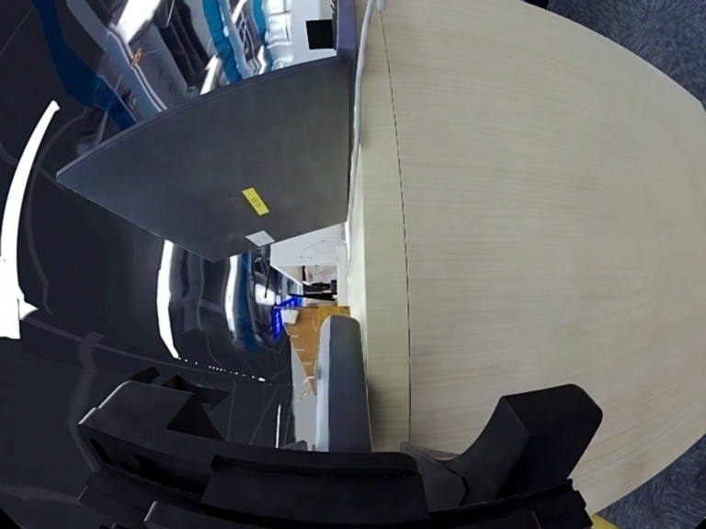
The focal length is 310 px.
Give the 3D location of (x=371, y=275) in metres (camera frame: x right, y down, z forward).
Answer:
(0.011, 0.006, 0.176)

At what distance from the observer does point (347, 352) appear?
17.9cm

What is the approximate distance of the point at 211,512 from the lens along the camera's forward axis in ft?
0.091

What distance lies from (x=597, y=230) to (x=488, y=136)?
116 millimetres

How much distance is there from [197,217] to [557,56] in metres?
0.443

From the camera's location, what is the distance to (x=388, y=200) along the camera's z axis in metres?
0.184

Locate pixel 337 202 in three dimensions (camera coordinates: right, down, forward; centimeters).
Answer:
(-2.1, -8.6, 41.9)

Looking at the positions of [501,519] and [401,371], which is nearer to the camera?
[501,519]

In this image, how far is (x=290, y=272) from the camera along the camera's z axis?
4.111ft

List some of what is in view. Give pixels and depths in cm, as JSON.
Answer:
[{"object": "light grey cable", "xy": [361, 64], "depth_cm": 14.9}, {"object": "grey laptop", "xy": [268, 156], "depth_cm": 25.8}, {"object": "grey card reader", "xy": [349, 401], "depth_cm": 14.6}]

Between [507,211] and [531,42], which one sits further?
[531,42]

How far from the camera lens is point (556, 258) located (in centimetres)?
18.2

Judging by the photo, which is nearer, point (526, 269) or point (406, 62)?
point (526, 269)

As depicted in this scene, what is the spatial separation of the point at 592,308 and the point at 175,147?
338mm

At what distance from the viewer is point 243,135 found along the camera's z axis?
216 millimetres

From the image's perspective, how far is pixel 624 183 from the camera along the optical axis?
19.6cm

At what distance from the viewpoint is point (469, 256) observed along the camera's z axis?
180 millimetres

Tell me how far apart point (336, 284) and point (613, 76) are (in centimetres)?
80.3
